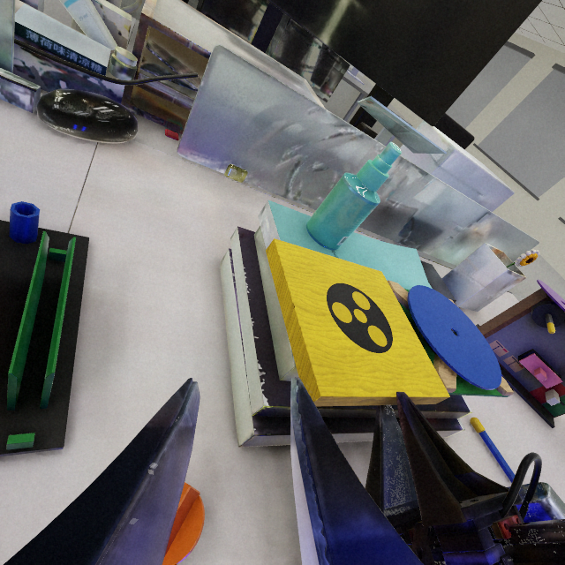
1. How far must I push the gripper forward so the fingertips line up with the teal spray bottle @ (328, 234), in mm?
That'd be 244mm.
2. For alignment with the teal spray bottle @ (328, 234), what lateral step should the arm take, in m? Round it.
Best guess: 0.07m to the right.
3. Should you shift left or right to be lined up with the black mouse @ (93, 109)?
Left, that's it.
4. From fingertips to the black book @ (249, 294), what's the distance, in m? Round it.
Around 0.21m, I'd say.
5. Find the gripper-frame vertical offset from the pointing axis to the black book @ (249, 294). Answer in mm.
Shift 81mm down.
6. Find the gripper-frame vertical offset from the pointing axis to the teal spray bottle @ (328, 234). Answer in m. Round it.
Go 0.04m down.
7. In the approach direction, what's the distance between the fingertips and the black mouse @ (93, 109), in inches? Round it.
15in forward.
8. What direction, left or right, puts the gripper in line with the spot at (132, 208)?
Confirmed: left.
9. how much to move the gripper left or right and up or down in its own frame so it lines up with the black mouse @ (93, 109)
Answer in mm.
It's 208mm to the left and 73mm up.
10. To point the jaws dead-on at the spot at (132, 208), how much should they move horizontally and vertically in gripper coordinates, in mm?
Go 154mm to the left and 27mm down.
